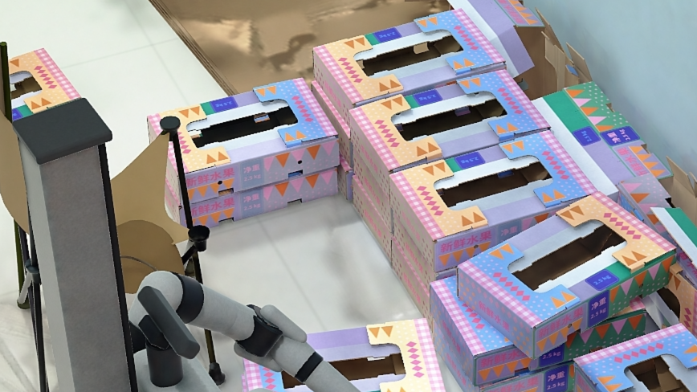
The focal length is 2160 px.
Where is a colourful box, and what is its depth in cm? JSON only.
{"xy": [522, 291], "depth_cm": 445.9}
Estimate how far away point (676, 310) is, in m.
4.736
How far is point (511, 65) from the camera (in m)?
5.204
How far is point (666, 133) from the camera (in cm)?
497.6
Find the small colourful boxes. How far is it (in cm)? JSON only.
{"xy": [230, 138], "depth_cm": 519.5}
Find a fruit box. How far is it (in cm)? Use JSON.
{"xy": [389, 153], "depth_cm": 483.4}
